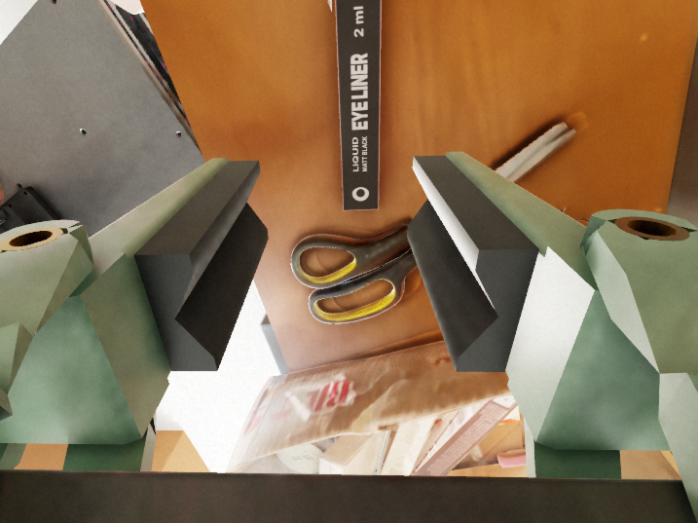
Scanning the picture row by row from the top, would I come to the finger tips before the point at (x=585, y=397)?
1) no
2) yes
2)
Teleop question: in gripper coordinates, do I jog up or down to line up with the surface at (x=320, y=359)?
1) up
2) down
2)
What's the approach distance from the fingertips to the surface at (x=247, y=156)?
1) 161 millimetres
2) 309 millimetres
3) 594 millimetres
1)
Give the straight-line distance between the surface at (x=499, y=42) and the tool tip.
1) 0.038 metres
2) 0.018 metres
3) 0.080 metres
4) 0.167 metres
4)
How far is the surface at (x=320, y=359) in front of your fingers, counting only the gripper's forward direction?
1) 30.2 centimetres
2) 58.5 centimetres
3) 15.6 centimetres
3)
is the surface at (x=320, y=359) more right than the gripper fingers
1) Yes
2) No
2)
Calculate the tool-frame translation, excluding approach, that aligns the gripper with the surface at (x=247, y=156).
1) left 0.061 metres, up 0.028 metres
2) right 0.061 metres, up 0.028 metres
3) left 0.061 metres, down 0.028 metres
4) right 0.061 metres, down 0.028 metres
3)
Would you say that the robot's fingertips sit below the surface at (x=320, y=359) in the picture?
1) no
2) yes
1)
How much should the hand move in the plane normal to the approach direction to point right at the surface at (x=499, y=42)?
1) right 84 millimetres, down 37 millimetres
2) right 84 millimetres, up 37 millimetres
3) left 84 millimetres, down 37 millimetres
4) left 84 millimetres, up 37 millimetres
2)
